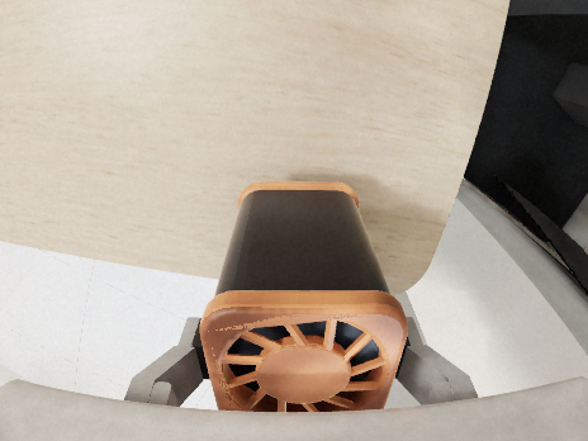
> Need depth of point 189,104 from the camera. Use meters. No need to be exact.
~0.19 meters
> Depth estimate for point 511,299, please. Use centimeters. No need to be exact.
~32 centimeters
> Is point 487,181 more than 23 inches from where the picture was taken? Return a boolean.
true
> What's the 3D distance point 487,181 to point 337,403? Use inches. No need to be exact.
~43 inches
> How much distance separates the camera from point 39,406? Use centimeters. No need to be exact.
~7 centimeters
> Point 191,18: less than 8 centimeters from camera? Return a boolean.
false
